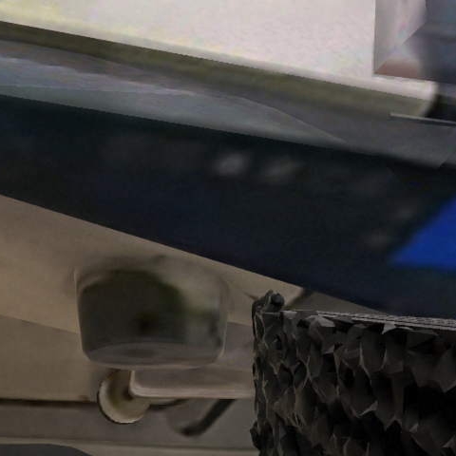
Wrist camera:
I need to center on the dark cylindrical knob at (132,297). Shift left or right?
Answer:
right
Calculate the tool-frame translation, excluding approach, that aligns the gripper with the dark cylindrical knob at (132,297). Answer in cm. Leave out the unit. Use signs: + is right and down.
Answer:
(1.6, 4.1)
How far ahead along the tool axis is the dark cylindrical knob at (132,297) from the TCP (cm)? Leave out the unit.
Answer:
12.0
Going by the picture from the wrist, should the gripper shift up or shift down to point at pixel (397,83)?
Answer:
up
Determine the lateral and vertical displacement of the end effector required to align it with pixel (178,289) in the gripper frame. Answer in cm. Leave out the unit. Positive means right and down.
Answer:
(3.0, 3.8)
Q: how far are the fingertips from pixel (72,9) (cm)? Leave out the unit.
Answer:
8.2
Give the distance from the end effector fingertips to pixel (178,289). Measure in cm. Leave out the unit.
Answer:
13.1
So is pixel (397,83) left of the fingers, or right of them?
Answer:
right
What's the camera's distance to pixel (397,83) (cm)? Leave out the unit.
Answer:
16.8
